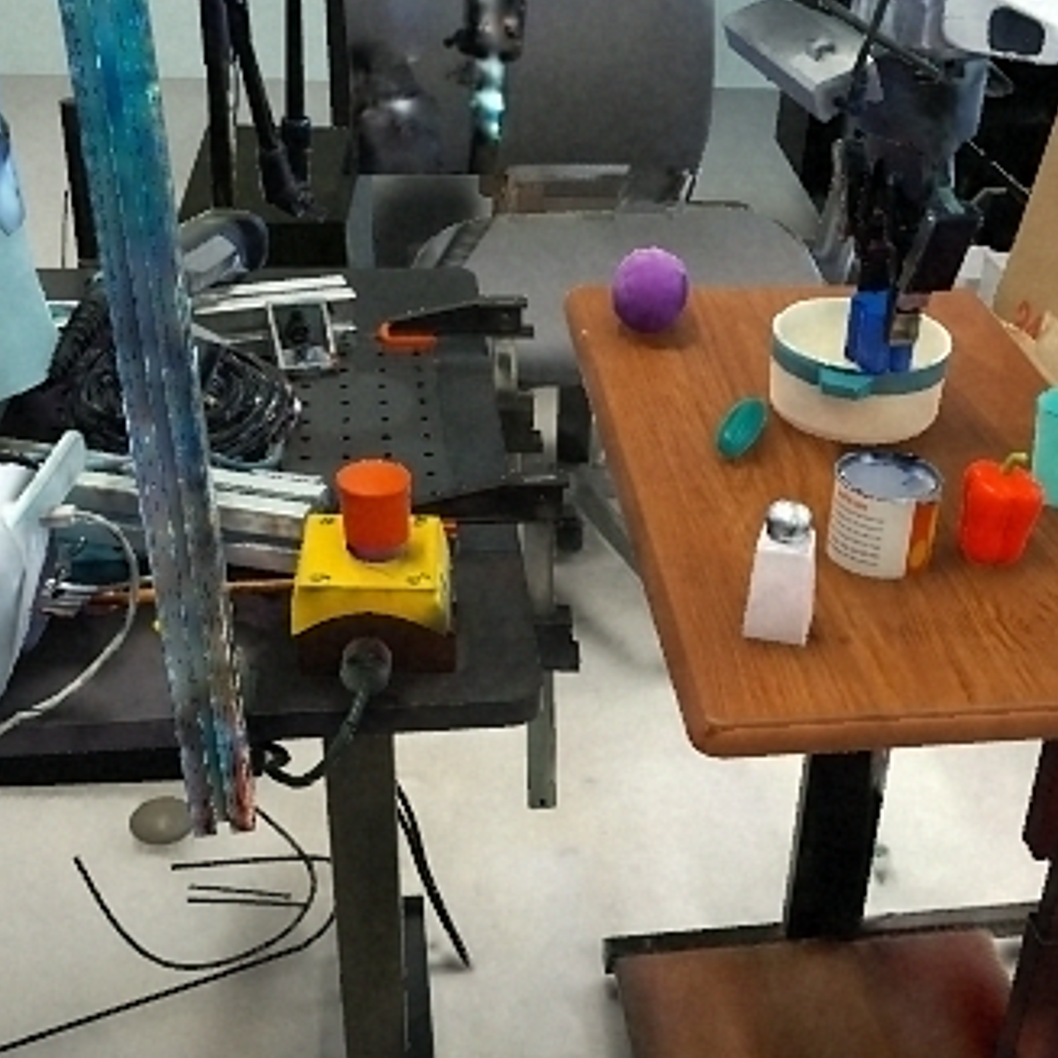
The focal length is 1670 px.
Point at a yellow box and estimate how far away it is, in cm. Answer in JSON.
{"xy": [399, 564], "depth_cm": 86.9}
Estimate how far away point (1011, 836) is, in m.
1.997
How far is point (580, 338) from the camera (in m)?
1.264
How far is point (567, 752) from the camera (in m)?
2.066
